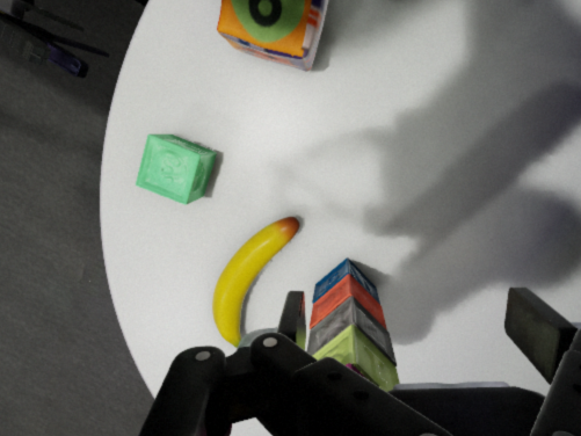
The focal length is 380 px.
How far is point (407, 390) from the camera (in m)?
0.096
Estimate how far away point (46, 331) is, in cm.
130.6
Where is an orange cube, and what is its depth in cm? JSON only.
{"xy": [346, 291], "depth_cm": 36.5}
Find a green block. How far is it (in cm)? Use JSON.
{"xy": [183, 175], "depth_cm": 37.6}
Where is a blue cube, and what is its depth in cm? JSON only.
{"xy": [364, 281], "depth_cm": 44.0}
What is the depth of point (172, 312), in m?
0.473
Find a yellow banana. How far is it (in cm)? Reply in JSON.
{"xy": [234, 284], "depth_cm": 42.3}
